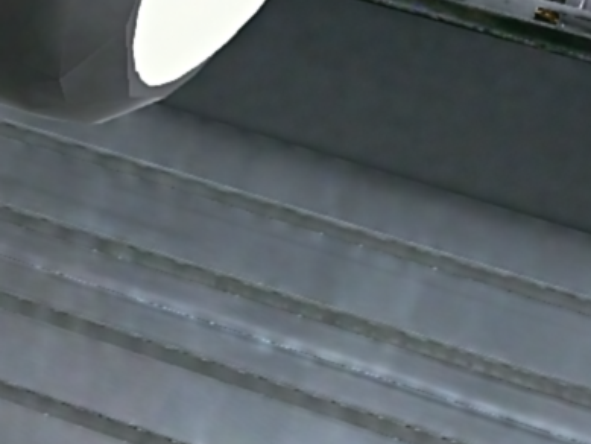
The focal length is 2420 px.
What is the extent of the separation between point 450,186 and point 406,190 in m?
0.023

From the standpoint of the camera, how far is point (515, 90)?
96.5 cm

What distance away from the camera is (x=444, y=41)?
0.949 m

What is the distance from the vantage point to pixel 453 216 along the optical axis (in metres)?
1.089

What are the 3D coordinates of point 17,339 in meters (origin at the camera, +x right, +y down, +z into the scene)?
(-0.126, 0.054, 1.096)

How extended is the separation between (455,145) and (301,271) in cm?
9.9

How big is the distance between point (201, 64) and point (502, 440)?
0.603 metres

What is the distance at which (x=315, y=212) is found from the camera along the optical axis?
109.9 cm

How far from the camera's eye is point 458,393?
105.5cm

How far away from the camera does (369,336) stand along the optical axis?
1085mm

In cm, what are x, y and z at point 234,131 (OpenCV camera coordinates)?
(-2.8, -4.2, 112.2)

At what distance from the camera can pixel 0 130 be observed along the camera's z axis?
115.4 centimetres

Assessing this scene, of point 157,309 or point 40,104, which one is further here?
point 157,309

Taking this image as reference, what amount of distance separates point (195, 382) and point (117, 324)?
4.7 centimetres

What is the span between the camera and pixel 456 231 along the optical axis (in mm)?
1085

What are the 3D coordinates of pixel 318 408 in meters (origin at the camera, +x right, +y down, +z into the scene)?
(0.010, 0.082, 1.075)

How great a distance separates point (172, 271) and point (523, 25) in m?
0.254

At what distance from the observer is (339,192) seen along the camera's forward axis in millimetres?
1101

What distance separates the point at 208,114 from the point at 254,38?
10.7 centimetres
